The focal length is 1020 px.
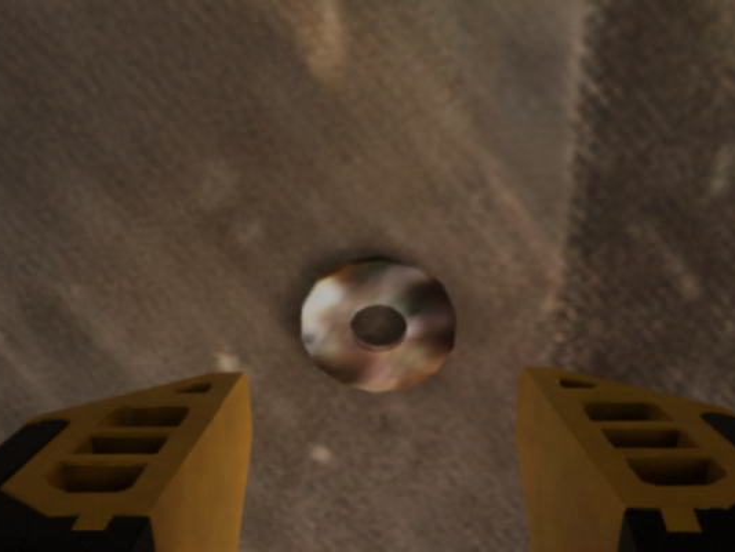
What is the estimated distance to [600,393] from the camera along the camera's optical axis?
0.150 metres

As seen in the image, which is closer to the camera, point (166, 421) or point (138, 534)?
point (138, 534)

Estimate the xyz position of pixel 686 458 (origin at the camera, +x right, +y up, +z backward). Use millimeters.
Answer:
(39, -22, -124)

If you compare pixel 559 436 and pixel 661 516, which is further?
pixel 559 436

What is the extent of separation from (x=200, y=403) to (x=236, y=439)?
14 millimetres

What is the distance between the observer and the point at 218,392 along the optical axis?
0.154 metres

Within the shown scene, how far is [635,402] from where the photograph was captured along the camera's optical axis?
0.147 m

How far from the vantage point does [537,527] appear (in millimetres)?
156

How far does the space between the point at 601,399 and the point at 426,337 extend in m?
0.054

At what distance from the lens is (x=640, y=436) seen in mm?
135

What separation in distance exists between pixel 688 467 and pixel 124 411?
0.078m

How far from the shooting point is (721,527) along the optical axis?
0.346ft

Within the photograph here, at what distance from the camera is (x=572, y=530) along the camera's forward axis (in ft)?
0.435

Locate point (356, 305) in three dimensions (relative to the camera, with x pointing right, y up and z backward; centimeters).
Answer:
(-0.2, -0.6, -19.3)

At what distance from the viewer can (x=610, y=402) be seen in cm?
14.7

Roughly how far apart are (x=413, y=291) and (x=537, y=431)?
45 mm

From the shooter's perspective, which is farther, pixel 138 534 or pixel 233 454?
pixel 233 454

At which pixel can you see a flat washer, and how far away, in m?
(377, 273), 0.189 m
